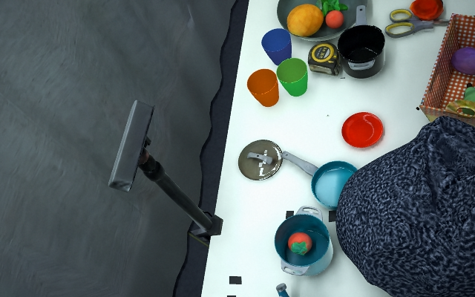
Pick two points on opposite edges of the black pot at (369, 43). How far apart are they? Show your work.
Physical size ≈ 19.5 cm
Edges: (361, 5), (361, 78)
Size in the image = 78 − 5 = 73 px
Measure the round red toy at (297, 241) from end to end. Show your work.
Physical size ≈ 4.8 cm
Edges: (290, 236), (309, 249)
Size in the image = √((309 − 290)² + (249 − 236)²) = 23 px
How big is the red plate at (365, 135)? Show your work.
Physical size ≈ 9.5 cm
Edges: (341, 129), (382, 129)
Size in the image = 382 − 341 = 41 px
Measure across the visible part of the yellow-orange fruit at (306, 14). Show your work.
Physical size ≈ 8.1 cm
Edges: (298, 6), (320, 27)
Size in the image = √((320 − 298)² + (27 − 6)²) = 30 px
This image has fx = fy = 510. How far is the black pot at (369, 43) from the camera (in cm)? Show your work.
Distance = focal length × physical size ÷ size in the image = 510 × 19.5 ÷ 73 = 136.2 cm
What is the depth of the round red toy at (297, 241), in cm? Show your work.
Distance = focal length × physical size ÷ size in the image = 510 × 4.8 ÷ 23 = 106.4 cm
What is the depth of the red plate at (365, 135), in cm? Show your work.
Distance = focal length × physical size ÷ size in the image = 510 × 9.5 ÷ 41 = 118.2 cm
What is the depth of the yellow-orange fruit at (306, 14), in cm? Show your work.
Distance = focal length × physical size ÷ size in the image = 510 × 8.1 ÷ 30 = 137.7 cm
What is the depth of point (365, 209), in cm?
99.1
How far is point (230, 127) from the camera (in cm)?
133.2
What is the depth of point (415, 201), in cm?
91.8
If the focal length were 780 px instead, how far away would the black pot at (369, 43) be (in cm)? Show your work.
Distance = focal length × physical size ÷ size in the image = 780 × 19.5 ÷ 73 = 208.4 cm
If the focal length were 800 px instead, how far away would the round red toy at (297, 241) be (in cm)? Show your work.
Distance = focal length × physical size ÷ size in the image = 800 × 4.8 ÷ 23 = 167.0 cm
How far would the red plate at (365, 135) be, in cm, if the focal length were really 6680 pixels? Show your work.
Distance = focal length × physical size ÷ size in the image = 6680 × 9.5 ÷ 41 = 1547.8 cm
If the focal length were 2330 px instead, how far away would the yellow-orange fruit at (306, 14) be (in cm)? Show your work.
Distance = focal length × physical size ÷ size in the image = 2330 × 8.1 ÷ 30 = 629.1 cm
